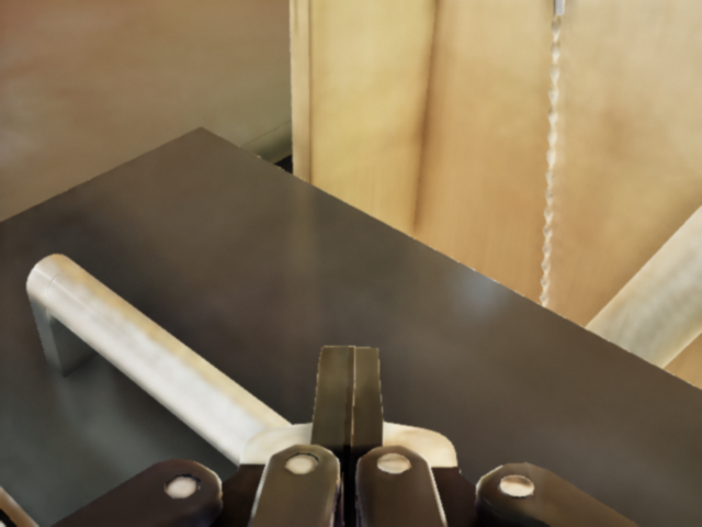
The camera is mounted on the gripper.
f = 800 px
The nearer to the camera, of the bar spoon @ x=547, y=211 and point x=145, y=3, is the bar spoon @ x=547, y=211.
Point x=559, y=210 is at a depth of 38 cm.
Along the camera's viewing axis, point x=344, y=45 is 33 cm out.
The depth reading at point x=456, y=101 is 39 cm.
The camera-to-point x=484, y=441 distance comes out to 22 cm.
